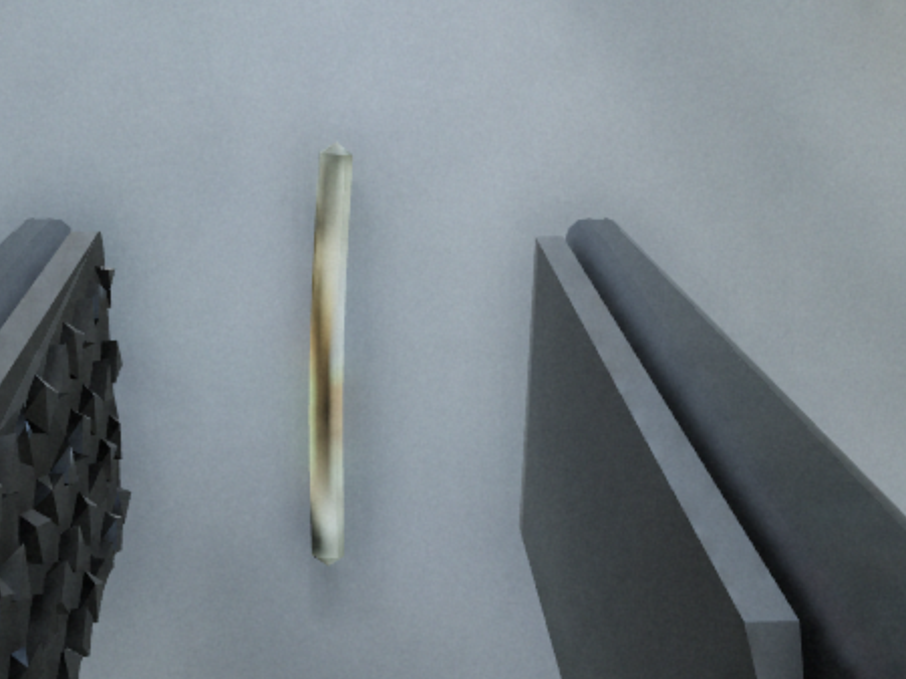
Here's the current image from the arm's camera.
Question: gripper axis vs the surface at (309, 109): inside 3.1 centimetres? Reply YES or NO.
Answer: YES

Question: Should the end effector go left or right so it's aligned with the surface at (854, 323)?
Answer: right

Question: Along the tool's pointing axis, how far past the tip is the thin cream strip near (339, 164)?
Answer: 3.0 centimetres

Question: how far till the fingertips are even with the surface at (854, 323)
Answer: 3.2 centimetres

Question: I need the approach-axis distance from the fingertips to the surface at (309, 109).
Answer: 3.4 centimetres

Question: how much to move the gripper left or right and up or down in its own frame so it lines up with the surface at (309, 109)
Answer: left 0.1 centimetres / up 1.5 centimetres

